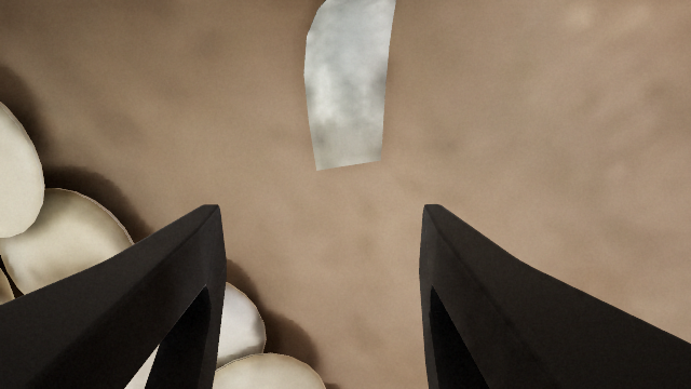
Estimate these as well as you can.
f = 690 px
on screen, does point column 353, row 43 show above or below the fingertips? above
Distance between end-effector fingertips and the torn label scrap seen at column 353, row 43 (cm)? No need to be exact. 6
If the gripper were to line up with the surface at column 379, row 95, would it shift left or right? right
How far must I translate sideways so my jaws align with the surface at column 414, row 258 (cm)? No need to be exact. right: 2
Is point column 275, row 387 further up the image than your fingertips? no
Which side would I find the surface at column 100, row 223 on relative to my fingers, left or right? left
